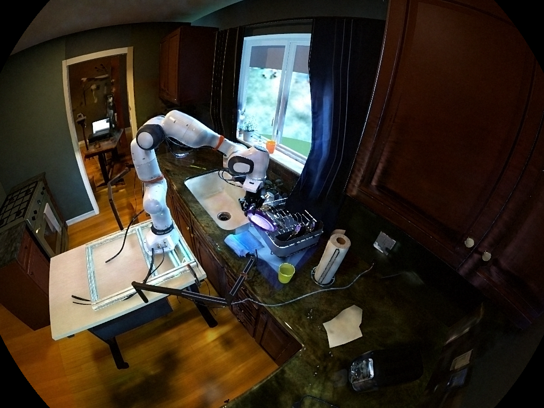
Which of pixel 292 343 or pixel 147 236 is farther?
pixel 147 236

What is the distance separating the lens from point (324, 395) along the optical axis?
0.537 meters

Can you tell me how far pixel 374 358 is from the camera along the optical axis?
0.532 m

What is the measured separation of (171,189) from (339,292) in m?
1.558

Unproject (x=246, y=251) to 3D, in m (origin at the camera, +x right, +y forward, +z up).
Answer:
(-0.133, 1.048, -0.245)

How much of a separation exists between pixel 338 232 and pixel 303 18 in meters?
1.172

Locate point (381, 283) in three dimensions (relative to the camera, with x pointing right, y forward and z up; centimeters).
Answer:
(61.6, 100.4, -44.8)

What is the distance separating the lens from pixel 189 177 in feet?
5.368

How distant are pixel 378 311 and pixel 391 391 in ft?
1.392

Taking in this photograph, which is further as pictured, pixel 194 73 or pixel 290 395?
pixel 194 73

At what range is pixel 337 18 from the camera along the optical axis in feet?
2.289

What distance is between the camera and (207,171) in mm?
1742

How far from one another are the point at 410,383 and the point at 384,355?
1.086ft

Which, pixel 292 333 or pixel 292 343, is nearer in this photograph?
pixel 292 333

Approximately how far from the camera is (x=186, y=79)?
5.190 feet

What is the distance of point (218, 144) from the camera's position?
0.879m

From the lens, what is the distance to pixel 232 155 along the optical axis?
83.3 centimetres
